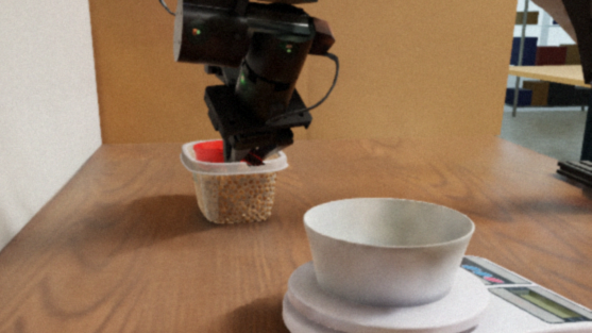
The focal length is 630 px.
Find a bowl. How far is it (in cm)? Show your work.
Pixel: (413, 261)
Edges: (311, 253), (464, 253)
Apparent size = 464 - 311 = 153 px
Real size ≈ 10.2 cm
Depth = focal length * real size / apparent size = 630 * 10.2 / 153 = 42.0 cm
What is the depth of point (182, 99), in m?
1.244
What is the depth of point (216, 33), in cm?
55.8
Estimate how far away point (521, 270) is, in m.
0.592
